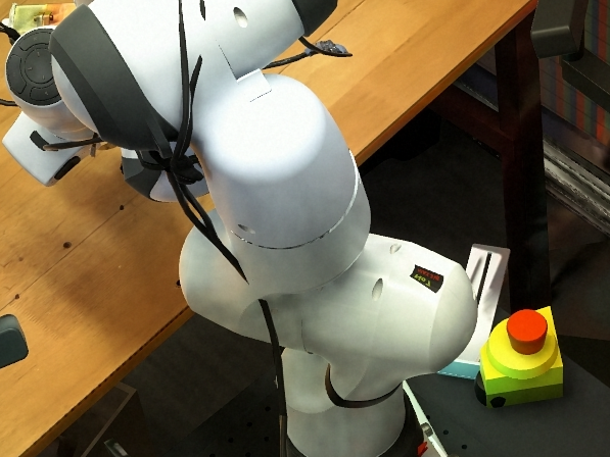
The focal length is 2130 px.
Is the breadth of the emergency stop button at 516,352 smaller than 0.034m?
No.
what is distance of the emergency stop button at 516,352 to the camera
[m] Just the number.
2.11
